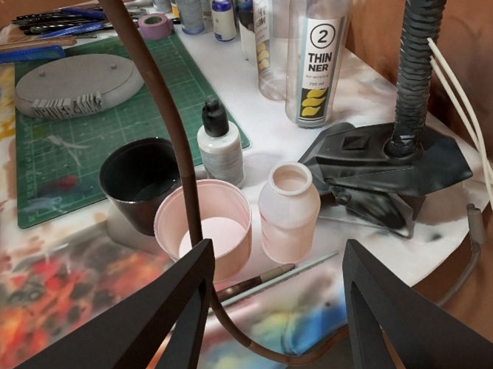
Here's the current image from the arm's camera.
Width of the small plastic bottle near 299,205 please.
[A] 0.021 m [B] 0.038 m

[B]

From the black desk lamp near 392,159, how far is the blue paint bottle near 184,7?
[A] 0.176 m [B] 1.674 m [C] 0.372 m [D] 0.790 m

[C]

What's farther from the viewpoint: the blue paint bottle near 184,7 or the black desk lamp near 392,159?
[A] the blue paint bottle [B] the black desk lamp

[A]

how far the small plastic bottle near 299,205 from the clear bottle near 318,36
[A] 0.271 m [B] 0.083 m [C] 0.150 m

[C]

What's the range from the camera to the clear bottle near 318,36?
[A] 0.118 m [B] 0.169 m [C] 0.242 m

[C]

